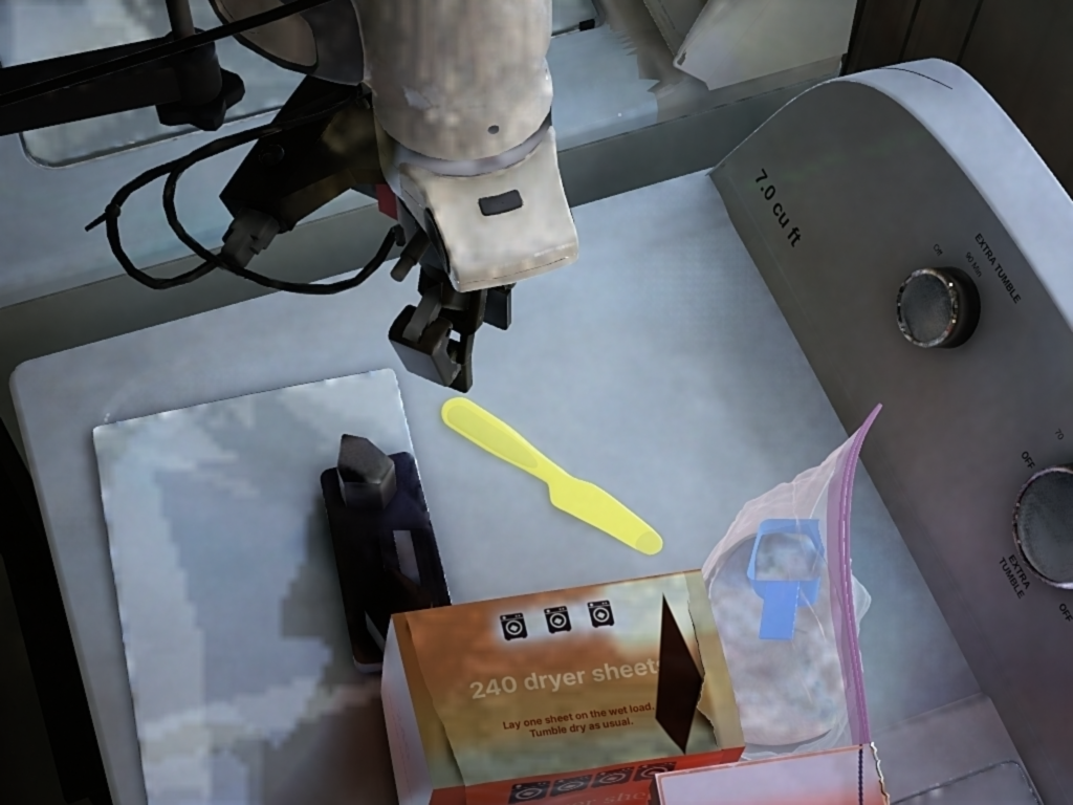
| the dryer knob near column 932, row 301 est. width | 5.2 cm. |
